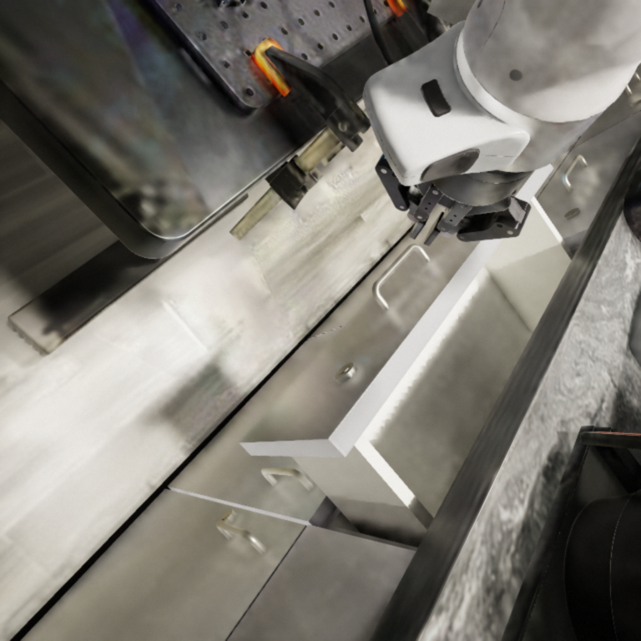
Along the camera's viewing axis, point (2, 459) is eighty-four centimetres out.
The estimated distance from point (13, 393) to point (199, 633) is sixty-six centimetres.
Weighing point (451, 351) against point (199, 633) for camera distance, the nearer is point (199, 633).
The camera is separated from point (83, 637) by sixty-one centimetres.
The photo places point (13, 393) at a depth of eighty-seven centimetres.
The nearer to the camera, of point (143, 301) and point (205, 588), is point (205, 588).
